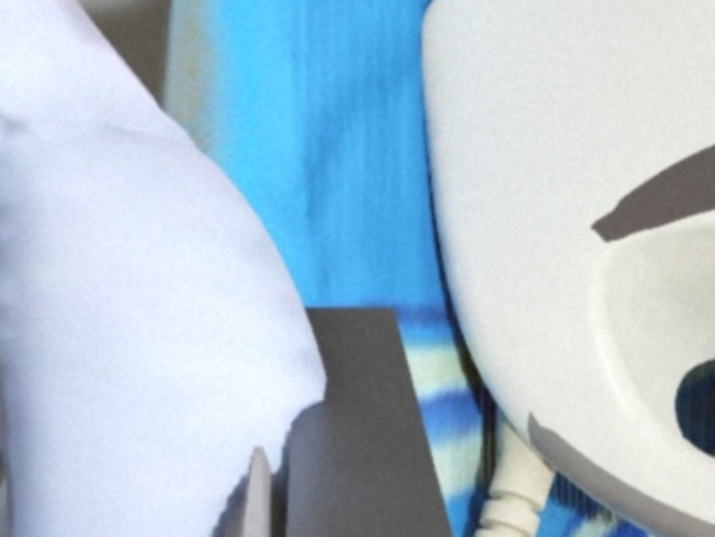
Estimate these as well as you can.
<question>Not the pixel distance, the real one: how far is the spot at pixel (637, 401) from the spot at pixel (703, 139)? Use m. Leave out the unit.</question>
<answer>0.058</answer>
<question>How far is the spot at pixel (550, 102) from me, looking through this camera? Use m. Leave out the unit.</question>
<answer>0.333</answer>
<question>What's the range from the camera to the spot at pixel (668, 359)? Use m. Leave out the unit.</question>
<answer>0.371</answer>
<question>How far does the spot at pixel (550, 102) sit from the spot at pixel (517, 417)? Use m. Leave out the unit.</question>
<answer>0.070</answer>
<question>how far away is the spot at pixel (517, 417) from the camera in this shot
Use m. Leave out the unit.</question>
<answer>0.341</answer>
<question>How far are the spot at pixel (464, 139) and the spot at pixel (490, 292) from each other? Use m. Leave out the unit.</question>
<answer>0.035</answer>
